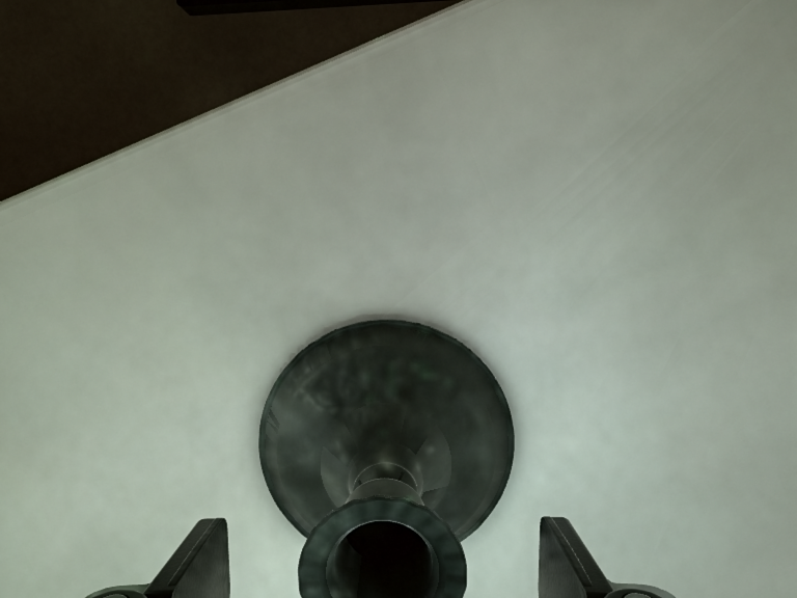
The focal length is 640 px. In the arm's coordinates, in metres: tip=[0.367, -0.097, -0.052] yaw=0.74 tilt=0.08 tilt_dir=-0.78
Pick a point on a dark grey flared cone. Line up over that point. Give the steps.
Dark grey flared cone: at (412, 484)
Going straight down, the gripper lands at: (384, 509)
Offset right in the image ≈ 0.008 m
Offset up in the image ≈ 0.000 m
Image right, in the arm's axes = (cos(yaw), sin(yaw)) = (cos(0.74), sin(0.74)) = (0.738, 0.674)
Image up, in the arm's axes = (-sin(yaw), cos(yaw)) = (-0.674, 0.738)
Move = offset right · image right + offset up · image up = 0.008 · (0.738, 0.674) + 0.000 · (-0.674, 0.738) = (0.006, 0.005) m
Target = tip + move = (0.367, -0.097) + (0.006, 0.005) = (0.373, -0.092) m
Length of the move = √(0.006² + 0.005²) = 0.008 m
Lined up already (within 0.02 m)? 0.008 < 0.02, so yes
